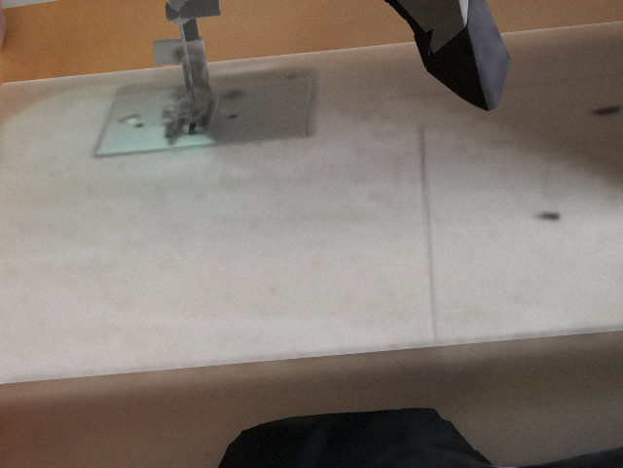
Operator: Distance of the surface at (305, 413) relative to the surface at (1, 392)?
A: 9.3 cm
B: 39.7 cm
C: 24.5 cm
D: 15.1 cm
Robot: A
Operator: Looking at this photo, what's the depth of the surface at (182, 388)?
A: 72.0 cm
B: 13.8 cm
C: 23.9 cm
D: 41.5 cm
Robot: A
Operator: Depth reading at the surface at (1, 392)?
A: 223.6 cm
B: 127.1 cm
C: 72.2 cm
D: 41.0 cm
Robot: C
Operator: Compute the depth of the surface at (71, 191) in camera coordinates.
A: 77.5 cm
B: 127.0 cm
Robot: A
